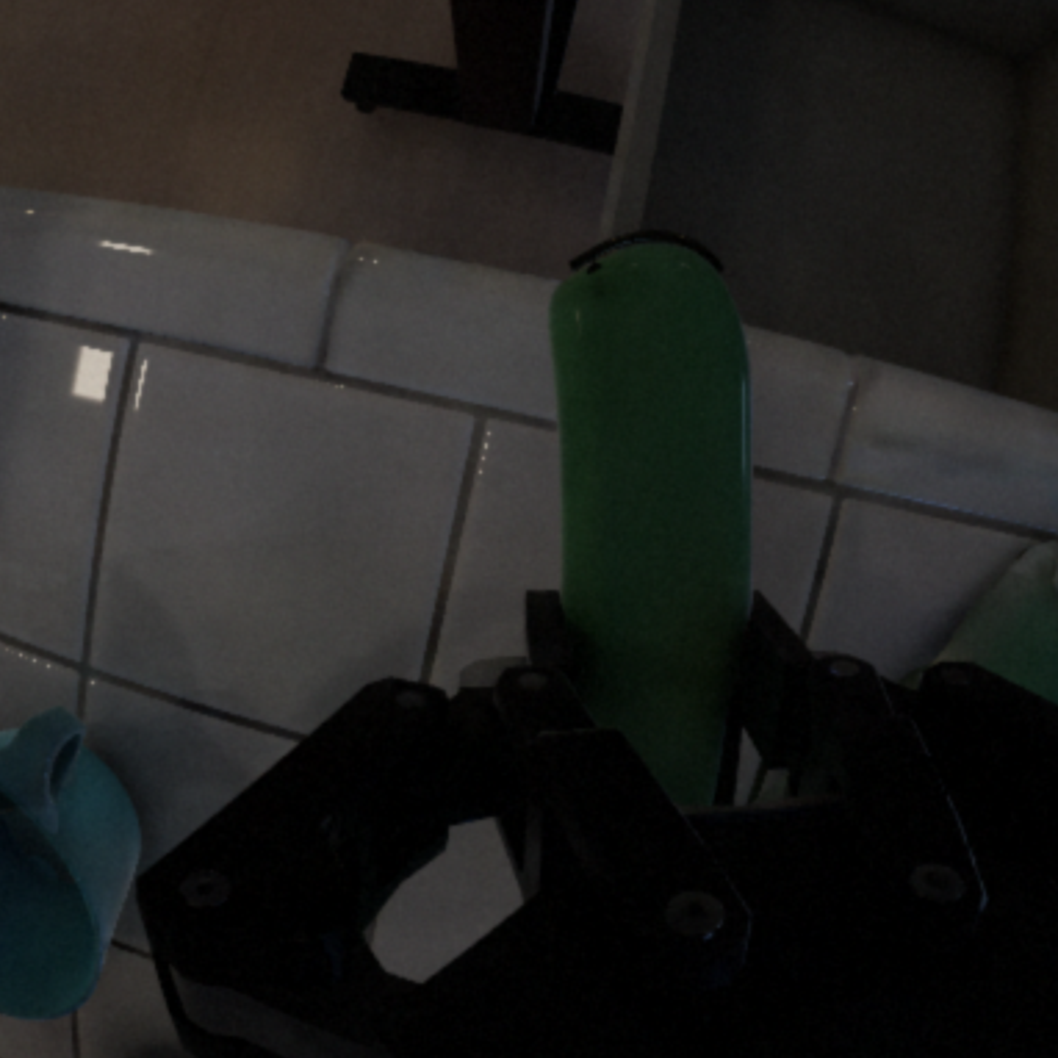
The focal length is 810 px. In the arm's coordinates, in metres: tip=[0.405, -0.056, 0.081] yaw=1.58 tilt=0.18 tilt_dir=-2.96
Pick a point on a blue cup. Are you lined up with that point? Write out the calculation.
Blue cup: at (20, 934)
Going straight down, the gripper lands at: (605, 574)
Gap right in the image ≈ -0.193 m
Gap up in the image ≈ -0.134 m
Image right, in the arm's axes = (cos(yaw), sin(yaw)) = (cos(1.58), sin(1.58)) = (-0.009, 1.000)
Image up, in the arm's axes = (-sin(yaw), cos(yaw)) = (-1.000, -0.009)
Move = gap right * image right + gap up * image up = -0.193 * (-0.009, 1.000) + (-0.134) * (-1.000, -0.009) = (0.136, -0.192) m
Target = tip + move = (0.405, -0.056) + (0.136, -0.192) = (0.541, -0.248) m
Distance to move = sqrt(0.136^2 + (-0.192)^2) = 0.235 m
Lined up (within 0.02 m)? 0.235 >= 0.02, so no
